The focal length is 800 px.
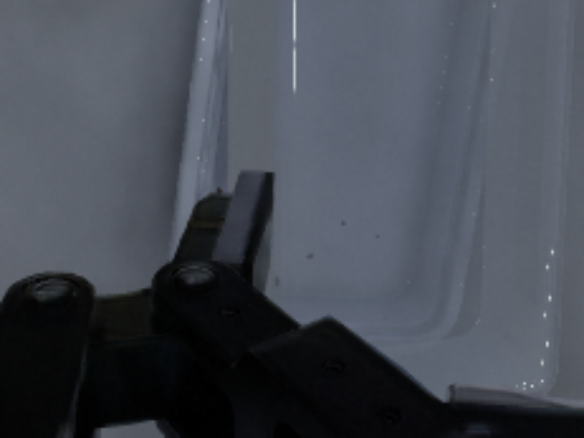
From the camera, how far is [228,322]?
0.349 feet

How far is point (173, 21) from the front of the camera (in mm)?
255

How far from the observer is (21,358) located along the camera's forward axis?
0.10 meters

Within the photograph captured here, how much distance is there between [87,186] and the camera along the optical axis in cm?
26.2

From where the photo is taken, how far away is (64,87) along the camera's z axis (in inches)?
9.95

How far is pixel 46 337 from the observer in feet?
0.33
